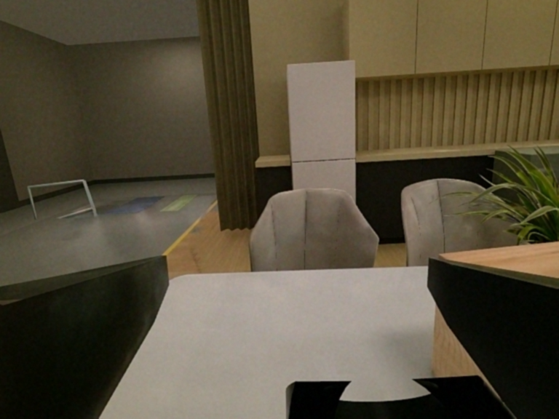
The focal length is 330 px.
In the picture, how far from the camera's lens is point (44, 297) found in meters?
0.058

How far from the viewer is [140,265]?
0.288 ft

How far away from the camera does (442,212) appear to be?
1.139 metres

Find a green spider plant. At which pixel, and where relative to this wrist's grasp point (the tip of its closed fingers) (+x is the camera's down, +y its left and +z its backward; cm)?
(544, 233), offset (3.1, -56.8, -61.2)

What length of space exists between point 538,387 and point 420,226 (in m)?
1.101

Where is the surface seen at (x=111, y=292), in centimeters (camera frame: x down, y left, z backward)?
(1.9, 3.9, -7.6)

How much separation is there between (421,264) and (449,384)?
120.1 cm

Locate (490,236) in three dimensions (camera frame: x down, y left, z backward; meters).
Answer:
(0.089, -0.707, -1.108)

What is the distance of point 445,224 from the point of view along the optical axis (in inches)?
45.03

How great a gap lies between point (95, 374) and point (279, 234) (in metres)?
1.109

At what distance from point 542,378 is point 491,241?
1235mm

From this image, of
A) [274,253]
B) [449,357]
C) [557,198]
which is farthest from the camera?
[274,253]

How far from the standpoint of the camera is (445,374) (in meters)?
0.508

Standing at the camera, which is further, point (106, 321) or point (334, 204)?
point (334, 204)

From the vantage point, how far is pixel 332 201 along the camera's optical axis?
3.834 feet

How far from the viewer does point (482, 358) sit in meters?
0.082

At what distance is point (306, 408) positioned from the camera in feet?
0.086

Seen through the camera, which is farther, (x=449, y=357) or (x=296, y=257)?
(x=296, y=257)
